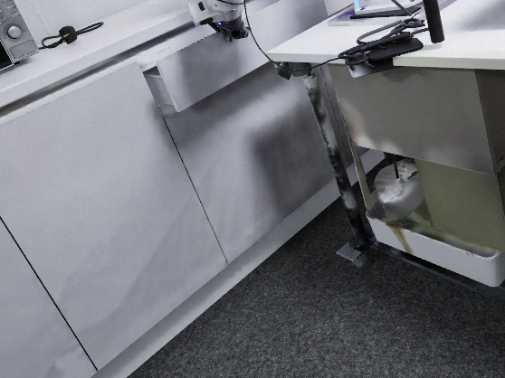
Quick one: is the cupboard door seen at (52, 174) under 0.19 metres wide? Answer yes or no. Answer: No.
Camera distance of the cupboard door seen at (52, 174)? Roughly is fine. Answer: 1.2 metres.
